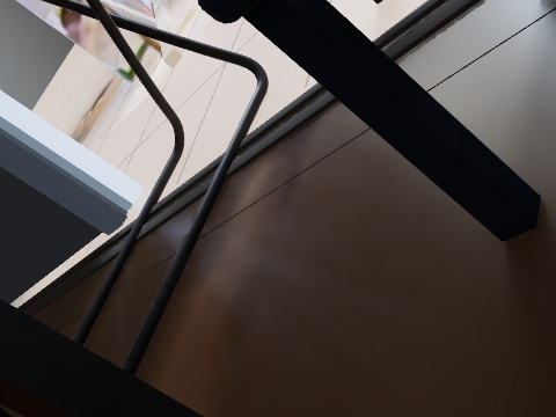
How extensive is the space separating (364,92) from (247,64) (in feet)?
2.351

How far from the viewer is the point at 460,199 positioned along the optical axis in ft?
1.717

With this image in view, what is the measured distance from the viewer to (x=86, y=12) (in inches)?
47.45

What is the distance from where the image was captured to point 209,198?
3.477 ft

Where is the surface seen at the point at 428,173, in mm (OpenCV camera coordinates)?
(91, -21, 515)

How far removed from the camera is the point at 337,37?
47.1 cm

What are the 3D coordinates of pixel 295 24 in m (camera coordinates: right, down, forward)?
(0.010, -0.099, 0.463)

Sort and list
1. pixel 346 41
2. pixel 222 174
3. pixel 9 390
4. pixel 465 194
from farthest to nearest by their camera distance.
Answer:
pixel 222 174, pixel 9 390, pixel 465 194, pixel 346 41

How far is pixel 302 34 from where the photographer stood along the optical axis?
46.7 centimetres

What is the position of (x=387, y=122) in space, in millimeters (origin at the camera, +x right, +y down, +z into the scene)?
(63, -50, 495)

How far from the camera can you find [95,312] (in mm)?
1191

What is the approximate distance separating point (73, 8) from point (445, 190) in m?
0.834

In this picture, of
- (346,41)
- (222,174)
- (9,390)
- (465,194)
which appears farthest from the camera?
(222,174)

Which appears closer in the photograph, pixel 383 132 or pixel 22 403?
pixel 383 132

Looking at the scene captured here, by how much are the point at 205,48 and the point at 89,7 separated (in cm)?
17.5

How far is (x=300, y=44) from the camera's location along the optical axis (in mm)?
473

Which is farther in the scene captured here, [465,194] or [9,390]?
[9,390]

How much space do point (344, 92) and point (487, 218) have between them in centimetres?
12.3

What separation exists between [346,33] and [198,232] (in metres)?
0.589

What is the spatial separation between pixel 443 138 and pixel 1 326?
301mm

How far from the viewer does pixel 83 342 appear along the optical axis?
1172mm

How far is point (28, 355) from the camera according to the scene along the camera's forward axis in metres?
0.554

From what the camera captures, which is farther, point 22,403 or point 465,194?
point 22,403
